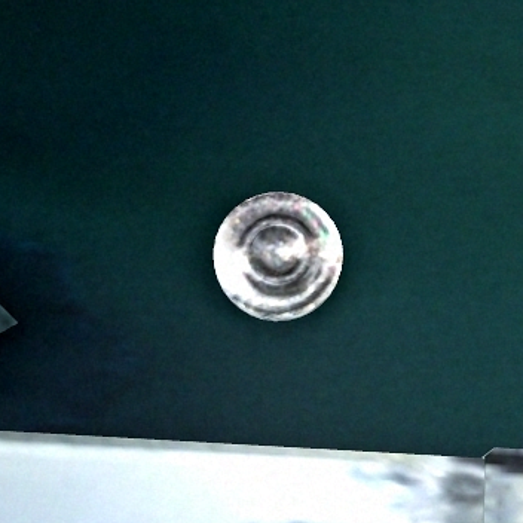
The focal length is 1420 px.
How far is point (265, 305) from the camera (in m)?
0.385
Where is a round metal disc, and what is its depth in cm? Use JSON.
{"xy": [277, 242], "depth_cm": 39.0}
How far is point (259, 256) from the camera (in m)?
0.388
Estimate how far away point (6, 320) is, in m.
0.364
